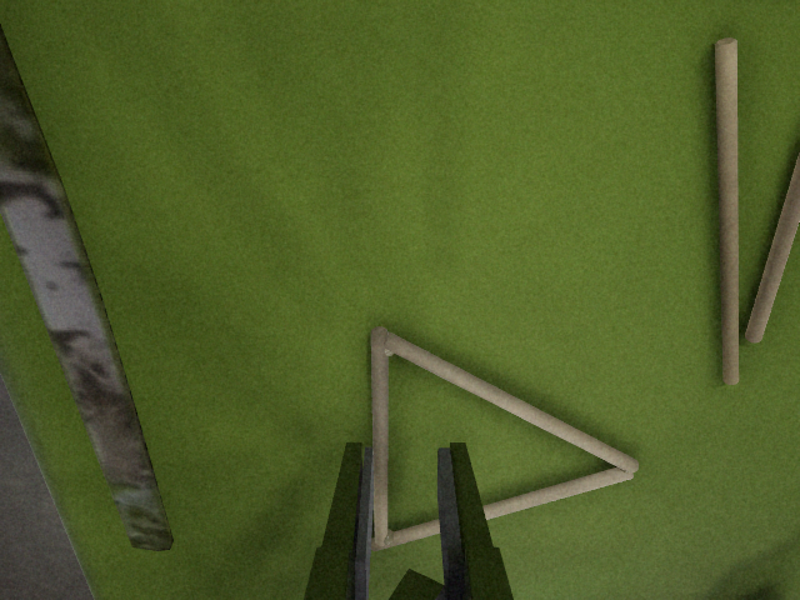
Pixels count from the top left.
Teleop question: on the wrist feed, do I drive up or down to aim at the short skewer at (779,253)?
Head up to aim at the short skewer at (779,253).
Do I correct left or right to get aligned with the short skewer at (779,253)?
I'd say right.
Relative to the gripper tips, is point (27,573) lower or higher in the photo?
Point (27,573) is lower in the photo.
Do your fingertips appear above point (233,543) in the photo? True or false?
True.
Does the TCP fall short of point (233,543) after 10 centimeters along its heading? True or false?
false
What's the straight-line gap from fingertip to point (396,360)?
The fingertips are 3.4 centimeters from point (396,360).
